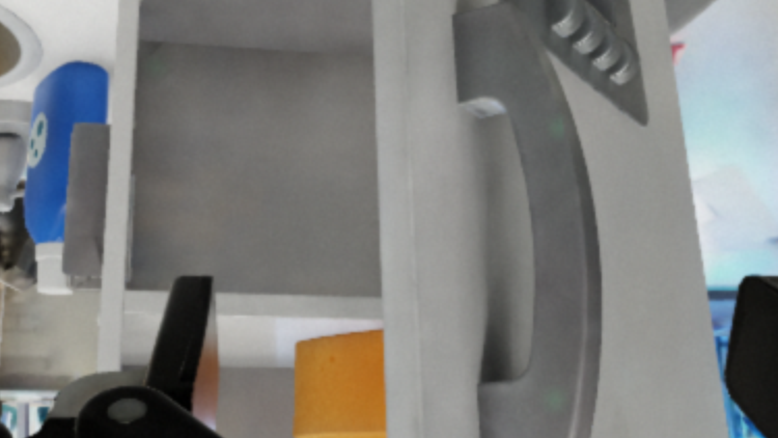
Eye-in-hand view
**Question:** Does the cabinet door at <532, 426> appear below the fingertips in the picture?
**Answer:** yep

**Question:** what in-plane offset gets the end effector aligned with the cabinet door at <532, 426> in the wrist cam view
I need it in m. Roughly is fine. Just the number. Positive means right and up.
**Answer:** [+0.03, -0.05]

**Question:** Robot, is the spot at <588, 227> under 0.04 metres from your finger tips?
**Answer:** nope

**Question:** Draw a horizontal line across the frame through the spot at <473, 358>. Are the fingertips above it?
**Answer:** yep

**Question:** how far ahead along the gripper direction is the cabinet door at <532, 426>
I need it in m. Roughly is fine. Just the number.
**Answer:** 0.03

